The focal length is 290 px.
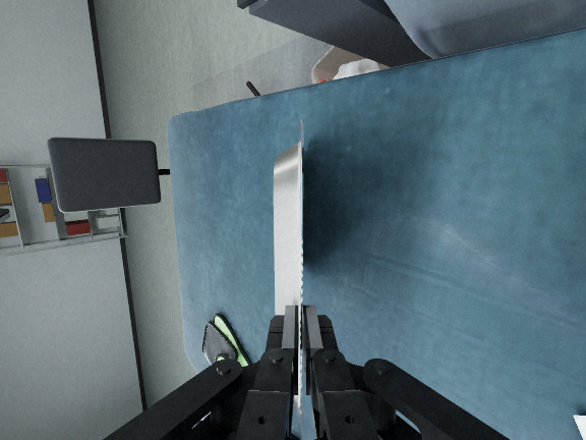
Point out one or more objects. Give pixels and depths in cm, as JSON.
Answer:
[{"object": "silver tray", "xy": [288, 171], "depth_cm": 14.2}]

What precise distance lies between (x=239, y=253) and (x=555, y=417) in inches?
17.90

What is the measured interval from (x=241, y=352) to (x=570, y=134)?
58.2 centimetres

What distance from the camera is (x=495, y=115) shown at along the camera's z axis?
0.706ft

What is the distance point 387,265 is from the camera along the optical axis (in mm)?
305

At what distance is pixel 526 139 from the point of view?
204 mm

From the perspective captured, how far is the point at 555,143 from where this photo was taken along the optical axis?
0.631ft

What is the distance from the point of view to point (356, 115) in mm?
307

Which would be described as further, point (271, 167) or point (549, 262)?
point (271, 167)

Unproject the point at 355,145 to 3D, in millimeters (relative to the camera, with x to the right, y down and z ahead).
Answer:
(68, -82, 313)

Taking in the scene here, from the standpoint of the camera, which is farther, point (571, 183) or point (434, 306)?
point (434, 306)

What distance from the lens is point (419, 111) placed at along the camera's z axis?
0.843 ft

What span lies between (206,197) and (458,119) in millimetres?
508

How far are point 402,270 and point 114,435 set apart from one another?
268 millimetres

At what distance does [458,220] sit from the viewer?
0.805 feet

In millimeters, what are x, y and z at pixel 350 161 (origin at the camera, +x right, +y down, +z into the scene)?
(64, -66, 322)

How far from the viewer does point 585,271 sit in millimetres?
191

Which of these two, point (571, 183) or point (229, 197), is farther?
point (229, 197)
